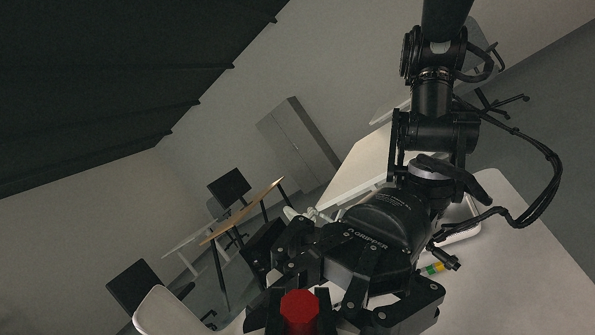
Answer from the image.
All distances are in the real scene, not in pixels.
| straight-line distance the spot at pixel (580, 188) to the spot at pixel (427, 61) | 163.8 centimetres |
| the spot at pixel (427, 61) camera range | 40.6 centimetres |
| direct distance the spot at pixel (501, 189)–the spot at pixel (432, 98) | 30.9 centimetres |
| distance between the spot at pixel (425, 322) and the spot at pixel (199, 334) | 154.9 centimetres |
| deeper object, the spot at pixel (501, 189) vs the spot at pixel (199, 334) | the spot at pixel (199, 334) |
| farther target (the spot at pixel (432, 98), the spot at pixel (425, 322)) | the spot at pixel (432, 98) |
